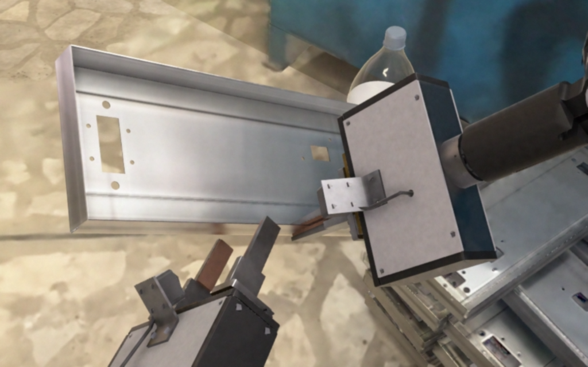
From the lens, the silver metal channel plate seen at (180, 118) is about 55.9 cm away.
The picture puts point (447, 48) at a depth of 109.3 cm.
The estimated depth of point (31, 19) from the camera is 149.3 cm.
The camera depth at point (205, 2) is 157.5 cm.
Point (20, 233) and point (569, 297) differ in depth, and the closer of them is point (569, 297).
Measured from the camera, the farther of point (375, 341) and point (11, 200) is point (11, 200).
